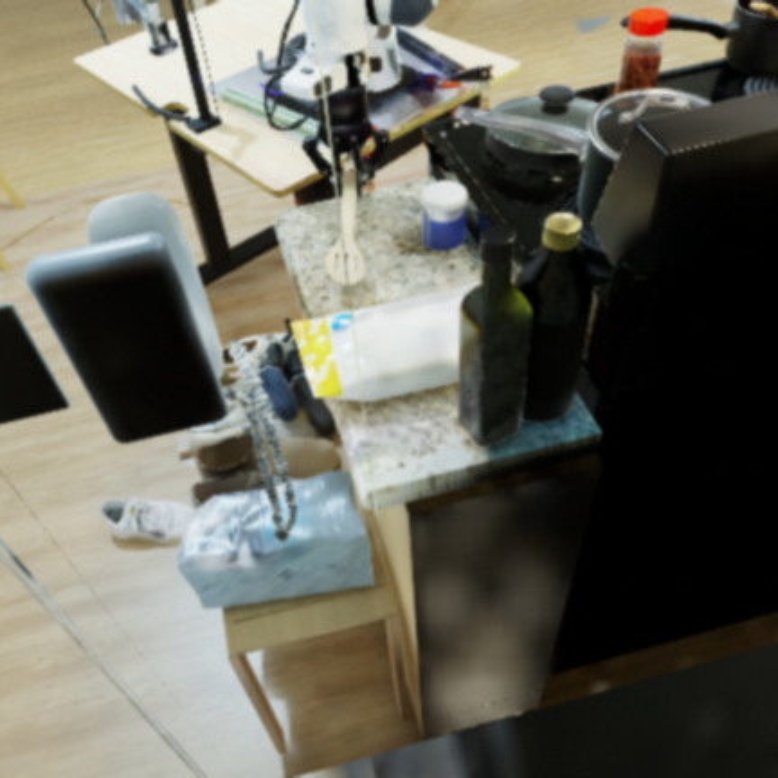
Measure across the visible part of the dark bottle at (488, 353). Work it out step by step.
Real size ≈ 7.1 cm
Endpoints: (459, 353), (529, 354)
Size in the image = √((529 - 459)² + (354 - 353)²) = 70 px
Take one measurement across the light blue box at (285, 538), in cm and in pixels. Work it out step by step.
Real size ≈ 27.9 cm
Endpoints: (178, 555), (365, 526)
Size in the image = √((365 - 178)² + (555 - 526)²) = 189 px
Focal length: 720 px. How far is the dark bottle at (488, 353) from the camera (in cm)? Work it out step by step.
Depth = focal length · real size / size in the image = 720 · 7.1 / 70 = 73.0 cm
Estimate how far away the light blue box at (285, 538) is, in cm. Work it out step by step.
Depth = focal length · real size / size in the image = 720 · 27.9 / 189 = 106.3 cm
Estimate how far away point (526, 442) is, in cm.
82.9
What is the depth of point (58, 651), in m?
1.632
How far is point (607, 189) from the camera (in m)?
0.695
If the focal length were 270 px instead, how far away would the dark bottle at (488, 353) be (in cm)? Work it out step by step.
Depth = focal length · real size / size in the image = 270 · 7.1 / 70 = 27.4 cm
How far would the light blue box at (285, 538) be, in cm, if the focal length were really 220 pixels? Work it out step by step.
Depth = focal length · real size / size in the image = 220 · 27.9 / 189 = 32.5 cm
